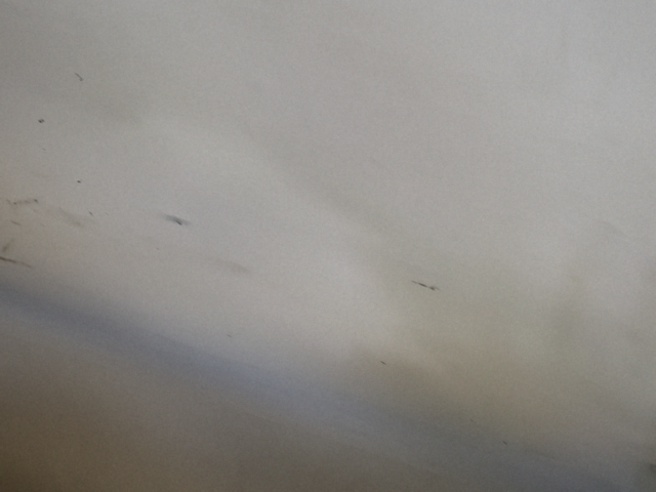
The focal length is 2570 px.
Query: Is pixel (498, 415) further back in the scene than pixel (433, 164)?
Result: yes
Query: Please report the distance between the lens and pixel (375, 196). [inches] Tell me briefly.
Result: 43.2 in or so.
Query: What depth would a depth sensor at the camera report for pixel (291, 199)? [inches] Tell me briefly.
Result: 44.3 in or so.
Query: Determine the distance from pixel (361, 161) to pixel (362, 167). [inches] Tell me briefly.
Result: 0.2 in or so.
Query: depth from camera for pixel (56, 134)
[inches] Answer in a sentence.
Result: It's 45.2 in away.
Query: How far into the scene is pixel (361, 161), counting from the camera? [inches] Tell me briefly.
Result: 42.3 in from the camera.
